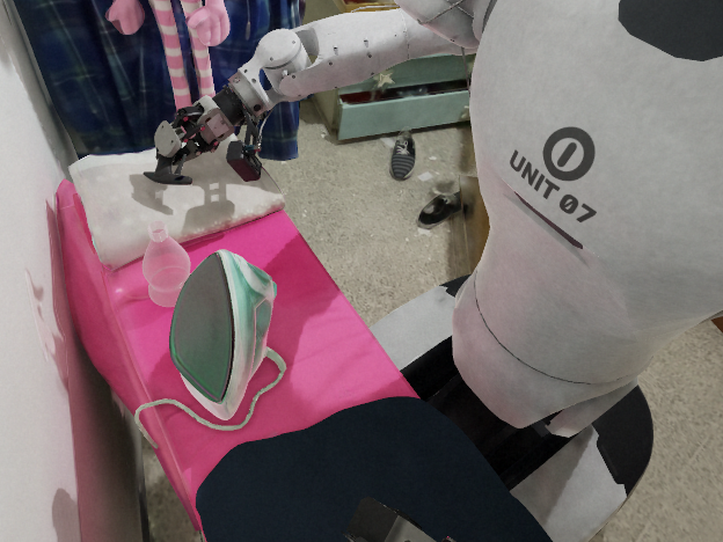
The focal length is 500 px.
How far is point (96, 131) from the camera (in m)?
1.070
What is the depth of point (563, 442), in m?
1.055
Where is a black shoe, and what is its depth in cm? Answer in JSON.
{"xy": [443, 206], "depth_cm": 191.4}
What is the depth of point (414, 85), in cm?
218.6
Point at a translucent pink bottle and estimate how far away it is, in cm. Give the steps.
Pixel: (161, 264)
Edges: (142, 263), (189, 263)
Span in the image = 189 − 142 = 47 px
Actual span ≈ 6.3 cm
Depth = focal length × actual span ÷ span in the image = 500 × 6.3 ÷ 47 = 67.0 cm
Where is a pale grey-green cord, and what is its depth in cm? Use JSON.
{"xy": [283, 367], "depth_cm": 68.6}
